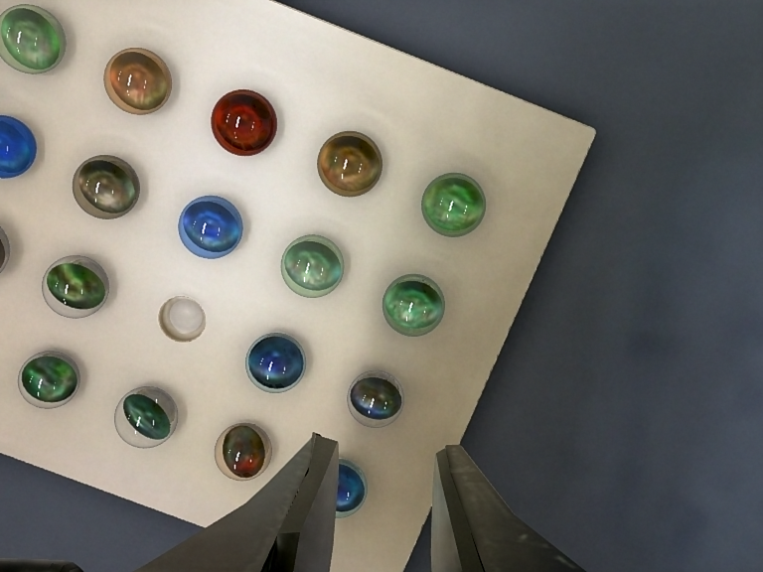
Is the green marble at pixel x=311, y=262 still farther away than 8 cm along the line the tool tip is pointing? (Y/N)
N
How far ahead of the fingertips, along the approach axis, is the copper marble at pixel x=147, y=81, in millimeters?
63 mm
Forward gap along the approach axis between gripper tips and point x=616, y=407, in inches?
1.5 in
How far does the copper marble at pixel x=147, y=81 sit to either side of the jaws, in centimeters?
left 5.2 cm
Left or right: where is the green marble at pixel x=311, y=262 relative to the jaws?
left
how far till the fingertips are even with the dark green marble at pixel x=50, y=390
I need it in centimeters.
2.6 cm
